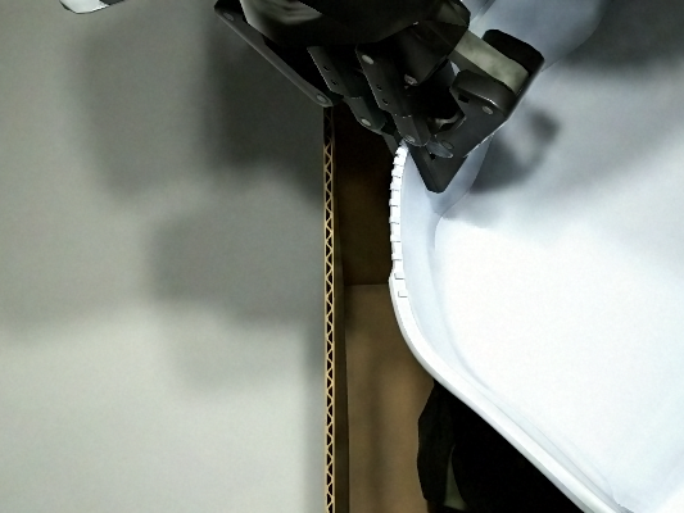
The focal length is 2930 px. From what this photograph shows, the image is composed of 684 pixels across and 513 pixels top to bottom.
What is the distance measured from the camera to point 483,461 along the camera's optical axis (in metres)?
1.244

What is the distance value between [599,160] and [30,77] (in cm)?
38.7

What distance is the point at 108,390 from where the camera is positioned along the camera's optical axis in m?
1.362

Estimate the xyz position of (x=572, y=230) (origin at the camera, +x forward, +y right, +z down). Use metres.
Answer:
(1.126, 0.089, -0.010)

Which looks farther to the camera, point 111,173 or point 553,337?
point 111,173

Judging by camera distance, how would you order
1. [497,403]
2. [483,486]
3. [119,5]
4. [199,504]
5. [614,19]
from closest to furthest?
[497,403]
[614,19]
[483,486]
[199,504]
[119,5]

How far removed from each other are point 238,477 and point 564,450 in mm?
288

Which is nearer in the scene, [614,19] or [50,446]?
[614,19]

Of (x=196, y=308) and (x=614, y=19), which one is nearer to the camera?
(x=614, y=19)

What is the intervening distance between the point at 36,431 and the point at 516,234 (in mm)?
323

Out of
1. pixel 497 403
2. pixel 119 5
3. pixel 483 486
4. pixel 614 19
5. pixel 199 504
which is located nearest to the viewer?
pixel 497 403

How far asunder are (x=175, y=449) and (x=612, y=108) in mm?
311

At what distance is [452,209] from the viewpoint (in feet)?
3.703

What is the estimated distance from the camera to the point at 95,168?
1.407m

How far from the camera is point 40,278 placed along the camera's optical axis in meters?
1.385

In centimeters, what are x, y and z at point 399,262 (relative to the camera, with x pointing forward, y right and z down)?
(106.9, 2.1, 0.2)

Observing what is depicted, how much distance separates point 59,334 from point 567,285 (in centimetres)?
33.7

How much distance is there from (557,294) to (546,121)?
7.2 centimetres

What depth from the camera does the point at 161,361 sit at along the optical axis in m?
1.367

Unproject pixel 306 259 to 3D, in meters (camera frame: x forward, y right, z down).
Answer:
(1.385, -0.017, 0.002)

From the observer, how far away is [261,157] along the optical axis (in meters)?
1.407

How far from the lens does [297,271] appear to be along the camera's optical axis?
138.3 cm

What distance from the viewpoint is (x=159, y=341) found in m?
1.371
